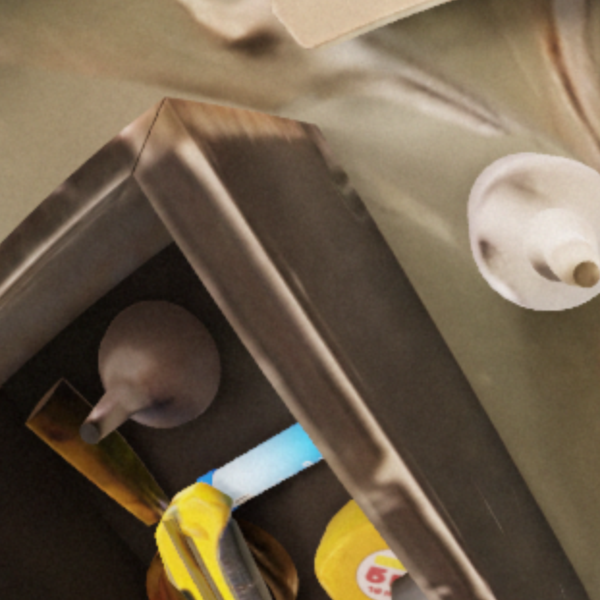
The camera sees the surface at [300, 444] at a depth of 28.4 centimeters.
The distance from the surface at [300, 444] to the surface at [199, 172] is 17.6 centimeters.
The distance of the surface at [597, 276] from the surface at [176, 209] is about 9.3 centimeters.
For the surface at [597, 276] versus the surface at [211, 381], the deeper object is the surface at [211, 381].
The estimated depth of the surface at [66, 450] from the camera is 30.1 centimeters.
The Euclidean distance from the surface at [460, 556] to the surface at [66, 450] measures 22.1 centimeters.
